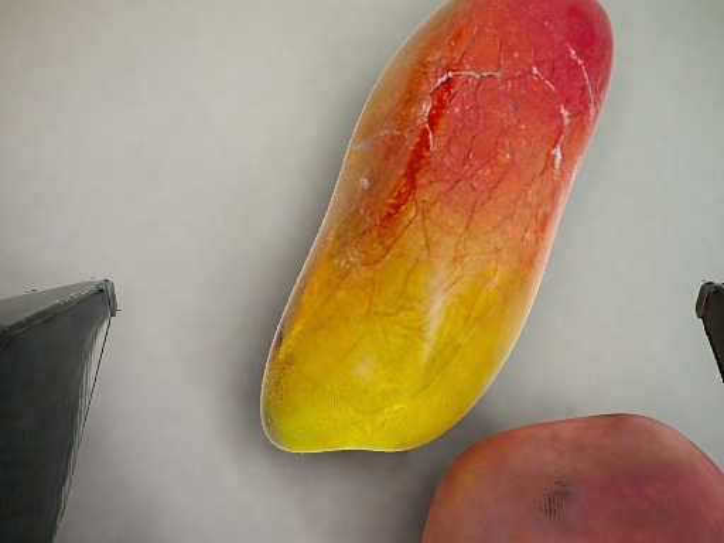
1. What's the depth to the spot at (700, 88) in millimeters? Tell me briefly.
194 mm.
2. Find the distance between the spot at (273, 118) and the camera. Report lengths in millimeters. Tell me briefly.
The depth is 168 mm.
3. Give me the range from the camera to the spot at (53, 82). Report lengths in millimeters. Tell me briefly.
161 mm.
